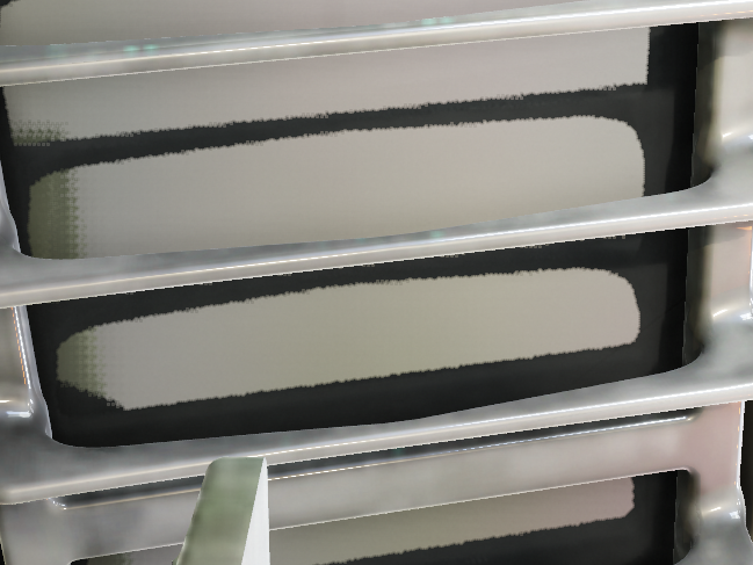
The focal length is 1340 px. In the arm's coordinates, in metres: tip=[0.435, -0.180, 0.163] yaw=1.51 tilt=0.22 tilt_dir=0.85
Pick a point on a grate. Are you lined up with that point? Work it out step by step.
Grate: pixel (48, 489)
Spot straight below the gripper: (349, 65)
Error right in the picture ≈ -0.080 m
Error up in the picture ≈ -0.086 m
Picture right, in the arm's axes = (cos(yaw), sin(yaw)) = (cos(1.51), sin(1.51)) = (0.061, 0.998)
Picture up, in the arm's axes = (-sin(yaw), cos(yaw)) = (-0.998, 0.061)
Move = error right × picture right + error up × picture up = -0.080 × (0.061, 0.998) + (-0.086) × (-0.998, 0.061) = (0.081, -0.085) m
Target = tip + move = (0.435, -0.180) + (0.081, -0.085) = (0.516, -0.265) m
Length of the move = √(0.081² + (-0.085)²) = 0.117 m
Lined up (within 0.02 m)? 0.117 ≥ 0.02, so no
